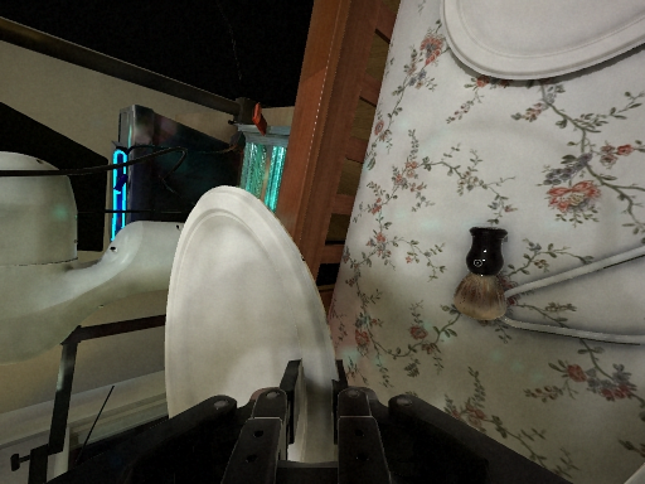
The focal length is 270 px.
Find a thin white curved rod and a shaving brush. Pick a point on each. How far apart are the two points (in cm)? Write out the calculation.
Thin white curved rod: at (558, 279), depth ~ 26.7 cm
Shaving brush: at (479, 303), depth ~ 29.3 cm
Offset in the image plane ~ 7.1 cm
Depth offset = 29.3 - 26.7 = 2.6 cm
Total distance = sqrt(offset in the image plane**2 + depth offset**2) = sqrt(7.1**2 + 2.6**2) = 7.6 cm
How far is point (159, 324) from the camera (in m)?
0.70
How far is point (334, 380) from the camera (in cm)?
12.3
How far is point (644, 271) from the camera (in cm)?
23.3
